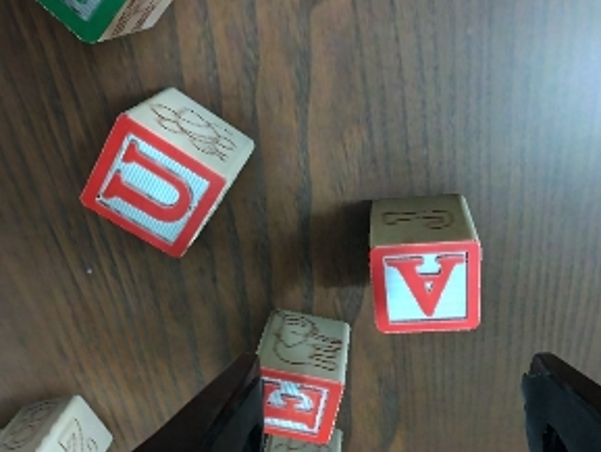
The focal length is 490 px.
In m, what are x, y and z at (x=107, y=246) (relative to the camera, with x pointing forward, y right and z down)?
(0.181, -0.067, 0.008)

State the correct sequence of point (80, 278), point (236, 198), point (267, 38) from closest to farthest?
point (267, 38), point (236, 198), point (80, 278)

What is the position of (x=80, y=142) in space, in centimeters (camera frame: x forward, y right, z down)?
(16.4, -6.8, -2.6)

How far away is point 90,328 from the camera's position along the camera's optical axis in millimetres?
201

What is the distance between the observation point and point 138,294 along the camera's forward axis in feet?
0.622

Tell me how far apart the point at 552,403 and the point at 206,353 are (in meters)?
0.146

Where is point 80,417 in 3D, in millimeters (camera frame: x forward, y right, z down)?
(216, -90, 80)

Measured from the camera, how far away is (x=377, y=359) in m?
0.187

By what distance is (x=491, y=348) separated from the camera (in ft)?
0.580

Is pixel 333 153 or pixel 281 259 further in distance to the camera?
pixel 281 259

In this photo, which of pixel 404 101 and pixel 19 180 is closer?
pixel 404 101

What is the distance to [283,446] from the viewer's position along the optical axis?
0.196m

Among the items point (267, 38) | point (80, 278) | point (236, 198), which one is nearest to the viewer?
point (267, 38)

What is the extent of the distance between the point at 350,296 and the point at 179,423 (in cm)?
11.4

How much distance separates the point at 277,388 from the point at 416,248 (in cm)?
6.8

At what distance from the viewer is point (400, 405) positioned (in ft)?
0.646

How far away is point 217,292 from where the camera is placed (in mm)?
184

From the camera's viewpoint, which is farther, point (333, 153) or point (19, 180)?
point (19, 180)

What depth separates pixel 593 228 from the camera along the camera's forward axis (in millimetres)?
149

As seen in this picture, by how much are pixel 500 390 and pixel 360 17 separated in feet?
0.480

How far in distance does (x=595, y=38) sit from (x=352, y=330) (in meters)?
0.122

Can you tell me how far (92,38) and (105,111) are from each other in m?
0.044

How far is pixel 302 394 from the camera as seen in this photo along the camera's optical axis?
160mm
